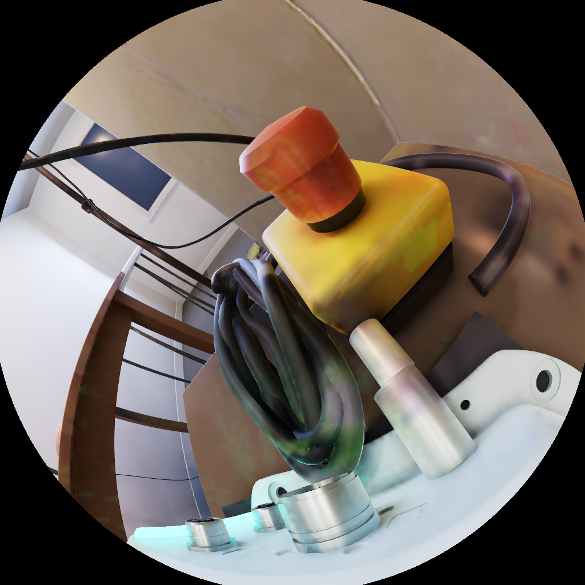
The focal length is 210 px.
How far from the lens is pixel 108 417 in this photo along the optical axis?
0.20 metres

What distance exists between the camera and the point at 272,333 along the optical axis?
0.14 m

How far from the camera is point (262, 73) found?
9.67 inches

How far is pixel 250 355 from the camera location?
123 mm

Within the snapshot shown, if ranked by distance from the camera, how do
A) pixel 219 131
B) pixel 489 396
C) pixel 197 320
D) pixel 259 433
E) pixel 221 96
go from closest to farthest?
pixel 489 396, pixel 259 433, pixel 221 96, pixel 219 131, pixel 197 320

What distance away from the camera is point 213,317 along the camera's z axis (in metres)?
1.55

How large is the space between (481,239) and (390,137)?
14.08 inches

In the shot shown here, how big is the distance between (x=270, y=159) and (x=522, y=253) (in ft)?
0.47

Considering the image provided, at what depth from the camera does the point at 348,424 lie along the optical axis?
6.4 centimetres

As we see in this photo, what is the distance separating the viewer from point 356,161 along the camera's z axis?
9.2 centimetres

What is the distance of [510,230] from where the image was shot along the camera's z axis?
67 millimetres

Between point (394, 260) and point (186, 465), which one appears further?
point (186, 465)

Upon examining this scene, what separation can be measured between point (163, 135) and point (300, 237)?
0.08 metres

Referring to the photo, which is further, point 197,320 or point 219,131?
point 197,320

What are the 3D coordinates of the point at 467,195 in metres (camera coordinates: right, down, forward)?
(0.130, -0.072, 0.103)

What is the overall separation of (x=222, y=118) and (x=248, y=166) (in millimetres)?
565

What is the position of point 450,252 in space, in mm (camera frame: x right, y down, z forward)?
(78, -20, 80)
